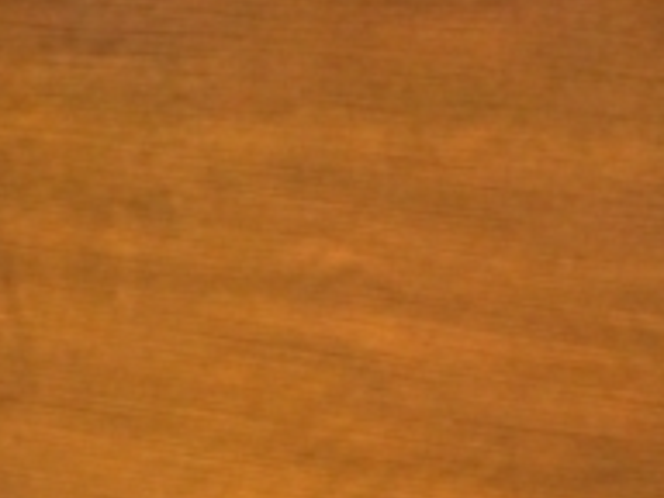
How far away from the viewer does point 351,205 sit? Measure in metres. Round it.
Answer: Estimated at 0.22 metres.
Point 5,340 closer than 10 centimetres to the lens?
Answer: no
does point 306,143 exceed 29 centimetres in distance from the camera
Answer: no
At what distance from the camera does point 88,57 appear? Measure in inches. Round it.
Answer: It's 9 inches away.
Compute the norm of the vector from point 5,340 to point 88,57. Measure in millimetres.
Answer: 42 millimetres or so.
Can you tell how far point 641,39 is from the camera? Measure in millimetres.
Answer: 218 millimetres from the camera.
